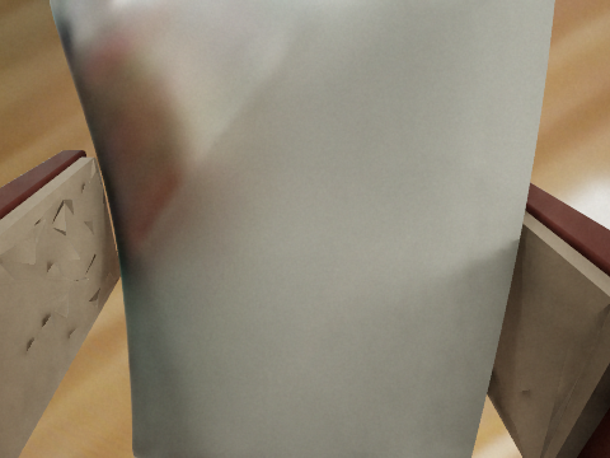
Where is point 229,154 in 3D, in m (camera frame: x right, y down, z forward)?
(-0.010, -0.010, 0.054)

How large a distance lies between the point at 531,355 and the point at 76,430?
186mm

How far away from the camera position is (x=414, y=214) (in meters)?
0.045

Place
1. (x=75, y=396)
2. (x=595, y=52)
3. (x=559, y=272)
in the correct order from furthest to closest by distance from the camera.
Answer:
(x=595, y=52) → (x=75, y=396) → (x=559, y=272)

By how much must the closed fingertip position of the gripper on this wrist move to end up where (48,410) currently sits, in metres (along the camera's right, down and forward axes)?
(-0.101, 0.078, 0.097)

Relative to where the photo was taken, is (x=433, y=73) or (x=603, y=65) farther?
(x=603, y=65)

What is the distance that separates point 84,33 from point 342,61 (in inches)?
1.67

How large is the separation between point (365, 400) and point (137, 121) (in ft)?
0.160

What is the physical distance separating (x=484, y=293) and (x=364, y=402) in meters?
0.017

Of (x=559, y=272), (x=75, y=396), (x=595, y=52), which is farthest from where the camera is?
(x=595, y=52)

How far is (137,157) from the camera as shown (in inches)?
2.37

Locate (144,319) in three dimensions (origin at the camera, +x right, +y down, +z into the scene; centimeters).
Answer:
(-2.3, 1.3, 5.9)

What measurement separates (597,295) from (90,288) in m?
0.061

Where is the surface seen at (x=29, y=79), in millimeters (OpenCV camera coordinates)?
(-119, -64, 171)

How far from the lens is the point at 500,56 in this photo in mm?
43

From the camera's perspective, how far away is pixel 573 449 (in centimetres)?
4.0

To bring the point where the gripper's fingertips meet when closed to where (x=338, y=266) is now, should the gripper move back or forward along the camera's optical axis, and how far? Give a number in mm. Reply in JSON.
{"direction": "back", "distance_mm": 23}

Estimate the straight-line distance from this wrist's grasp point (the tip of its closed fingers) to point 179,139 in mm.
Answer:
20

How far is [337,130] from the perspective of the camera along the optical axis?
1.90 inches

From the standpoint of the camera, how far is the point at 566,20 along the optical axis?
198 mm

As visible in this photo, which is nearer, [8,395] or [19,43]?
[8,395]

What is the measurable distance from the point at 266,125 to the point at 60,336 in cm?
3.7

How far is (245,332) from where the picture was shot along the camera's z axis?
0.052 m

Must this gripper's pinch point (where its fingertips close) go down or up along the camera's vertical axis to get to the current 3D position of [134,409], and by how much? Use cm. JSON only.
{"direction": "down", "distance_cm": 2.8}

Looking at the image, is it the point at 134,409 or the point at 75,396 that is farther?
the point at 75,396

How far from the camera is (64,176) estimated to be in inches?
2.15

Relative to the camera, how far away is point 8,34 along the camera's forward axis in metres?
0.171
